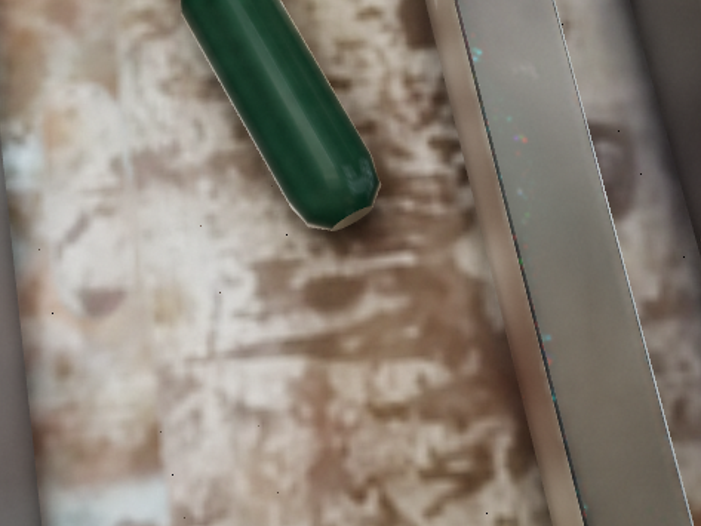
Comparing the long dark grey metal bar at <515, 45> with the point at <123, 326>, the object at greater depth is the point at <123, 326>.
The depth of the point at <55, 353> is 198 mm.
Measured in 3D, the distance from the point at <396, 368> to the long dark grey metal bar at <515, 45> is 75 mm.
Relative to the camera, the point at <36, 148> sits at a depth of 205 mm.
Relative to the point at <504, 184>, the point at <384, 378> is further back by 37 mm.
